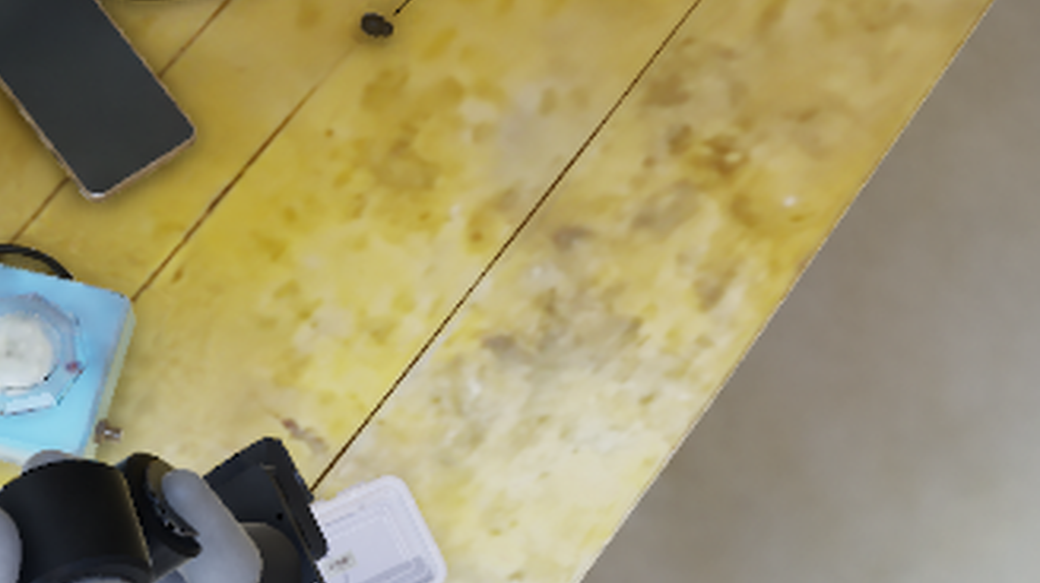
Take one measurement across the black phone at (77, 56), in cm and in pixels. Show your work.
Actual size ≈ 7.6 cm
Edge pixels: (15, 104), (117, 27)
Apparent size = √((117 - 15)² + (104 - 27)²) = 128 px
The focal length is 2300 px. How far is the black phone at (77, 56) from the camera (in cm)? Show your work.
Depth = focal length · actual size / apparent size = 2300 · 7.6 / 128 = 136.6 cm
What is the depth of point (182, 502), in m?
1.079
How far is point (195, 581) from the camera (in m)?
1.112
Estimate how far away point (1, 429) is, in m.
1.258
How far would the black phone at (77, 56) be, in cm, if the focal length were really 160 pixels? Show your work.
Depth = focal length · actual size / apparent size = 160 · 7.6 / 128 = 9.5 cm
